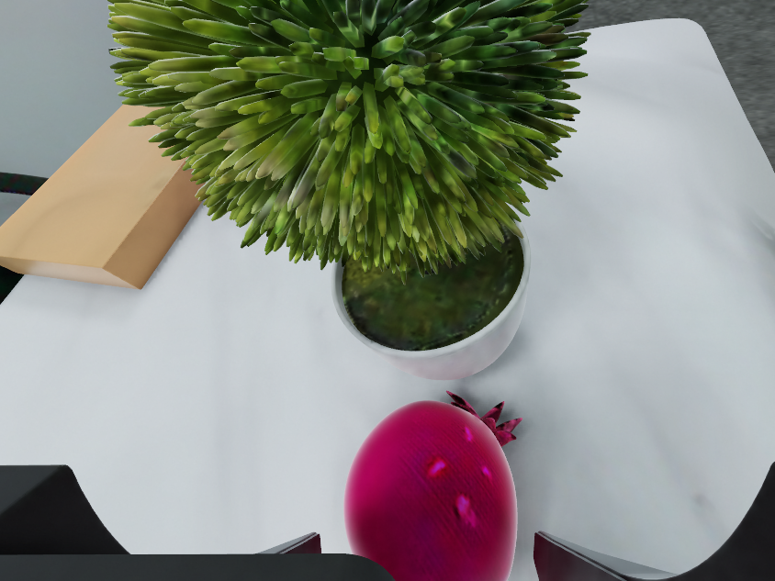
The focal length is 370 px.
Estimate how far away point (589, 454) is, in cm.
18.9
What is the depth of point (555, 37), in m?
0.079
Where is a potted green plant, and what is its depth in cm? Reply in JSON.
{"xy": [379, 52], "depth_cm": 6.8}
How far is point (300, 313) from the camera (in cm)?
27.8
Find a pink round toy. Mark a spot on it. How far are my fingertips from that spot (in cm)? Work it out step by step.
Where the fingertips would meet: pixel (427, 543), depth ~ 12.9 cm
Pink round toy: pixel (458, 512), depth ~ 13.2 cm
Ahead = object depth - fingertip depth = 13.2 - 12.9 = 0.3 cm
Right of the fingertips ~ 1.1 cm
Down from the fingertips ~ -0.9 cm
Distance = sqrt(ahead**2 + right**2 + down**2) = sqrt(0.3**2 + 1.1**2 + (-0.9)**2) = 1.5 cm
